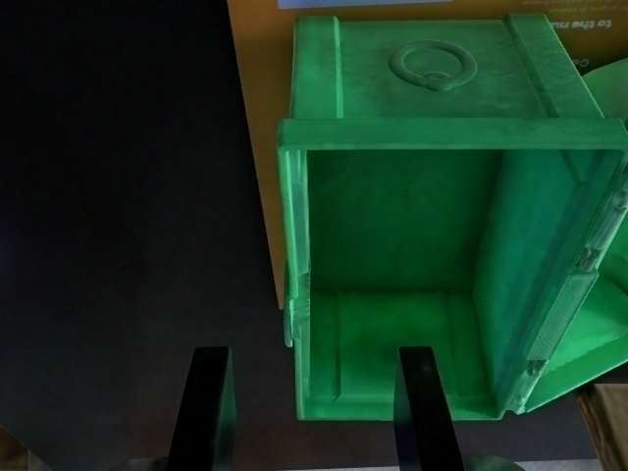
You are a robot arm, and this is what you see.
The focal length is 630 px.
With the spot at <615, 200> set to zero depth, the spot at <217, 201> sits at 0.100 metres.
The spot at <468, 313> appears at a camera distance of 0.265 metres.
The photo places the spot at <208, 285> at a depth of 0.288 metres.
Depth-wise, the spot at <378, 172> exceeds the spot at <224, 453> by 0.101 metres.
From the lens, the spot at <430, 199> is about 0.227 metres away.
